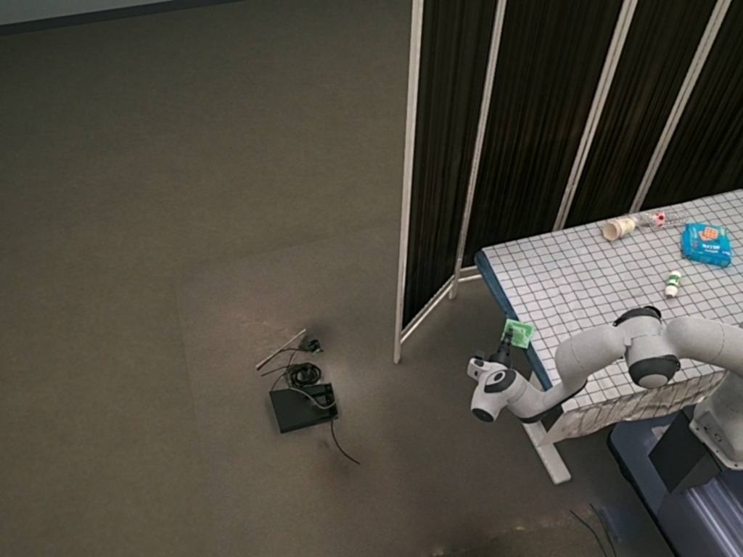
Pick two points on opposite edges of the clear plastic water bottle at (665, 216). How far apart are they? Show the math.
Real size ≈ 19.8 cm
Endpoints: (637, 221), (689, 213)
Size in the image = √((689 - 637)² + (221 - 213)²) = 53 px
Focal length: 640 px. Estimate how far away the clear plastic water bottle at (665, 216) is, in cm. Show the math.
Depth = focal length · real size / size in the image = 640 · 19.8 / 53 = 239.1 cm
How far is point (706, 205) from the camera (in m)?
2.52
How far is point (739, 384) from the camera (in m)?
1.73
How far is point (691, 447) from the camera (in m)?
1.95
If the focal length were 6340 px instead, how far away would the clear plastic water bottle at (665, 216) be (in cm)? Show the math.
Depth = focal length · real size / size in the image = 6340 · 19.8 / 53 = 2368.5 cm
